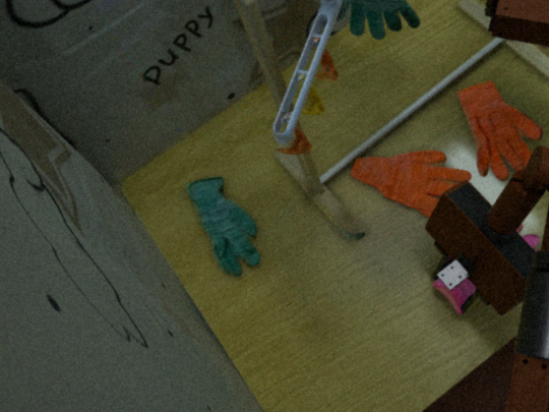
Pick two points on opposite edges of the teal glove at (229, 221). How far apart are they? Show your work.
Physical size ≈ 7.5 cm
Endpoints: (206, 232), (248, 214)
Size in the image = √((248 − 206)² + (232 − 214)²) = 46 px
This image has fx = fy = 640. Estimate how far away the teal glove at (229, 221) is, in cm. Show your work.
Distance = focal length × physical size / size in the image = 640 × 7.5 / 46 = 104.3 cm
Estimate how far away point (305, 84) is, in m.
0.694
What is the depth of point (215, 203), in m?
1.061
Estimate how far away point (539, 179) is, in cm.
68.9
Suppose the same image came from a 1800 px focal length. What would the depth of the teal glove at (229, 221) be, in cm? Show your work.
Distance = focal length × physical size / size in the image = 1800 × 7.5 / 46 = 293.5 cm
